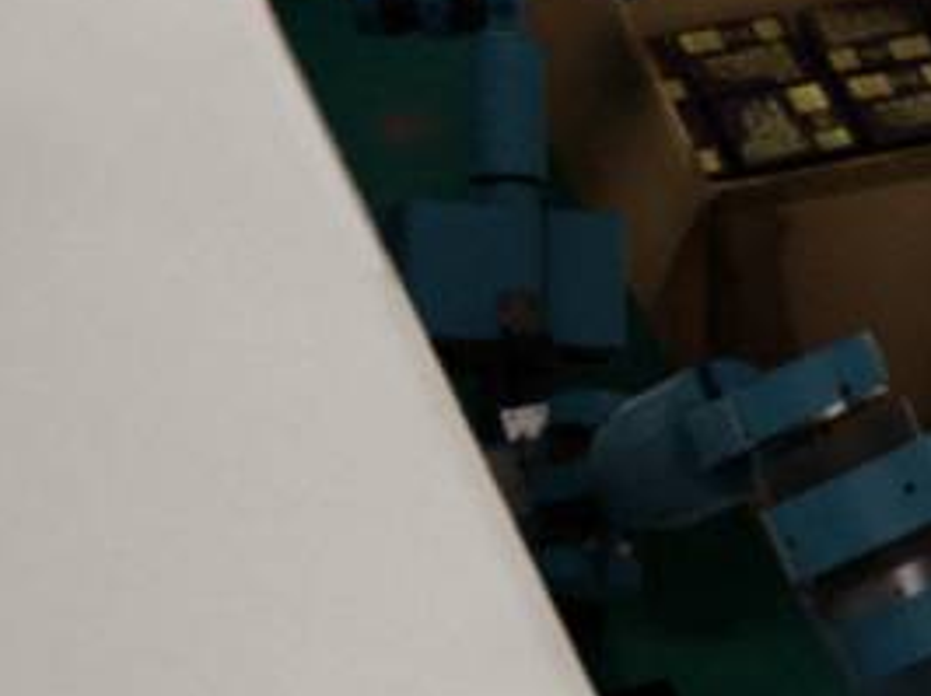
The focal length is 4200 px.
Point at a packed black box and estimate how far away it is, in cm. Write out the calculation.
Pixel: (719, 57)
Opposite edges: (690, 65), (797, 47)
Apparent size = √((797 − 690)² + (65 − 47)²) = 109 px
Real size ≈ 8.7 cm
Distance from the camera = focal length × real size ÷ apparent size = 4200 × 8.7 ÷ 109 = 335.2 cm
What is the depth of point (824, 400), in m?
1.890
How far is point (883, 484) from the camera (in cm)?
188.7
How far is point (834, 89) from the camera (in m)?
3.288
